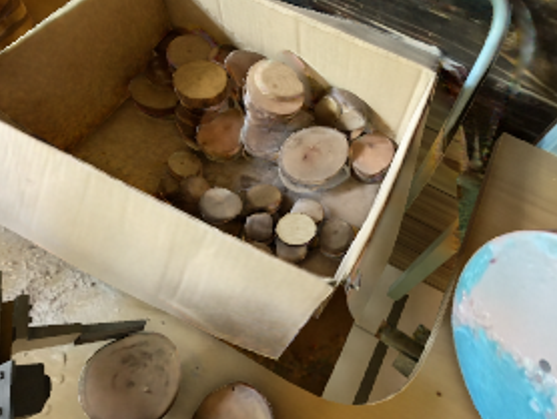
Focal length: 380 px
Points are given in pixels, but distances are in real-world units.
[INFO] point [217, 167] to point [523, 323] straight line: 36.0 cm.
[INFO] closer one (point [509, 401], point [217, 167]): Point [509, 401].
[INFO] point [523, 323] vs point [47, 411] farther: Point [47, 411].
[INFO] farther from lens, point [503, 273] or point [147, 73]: Point [147, 73].
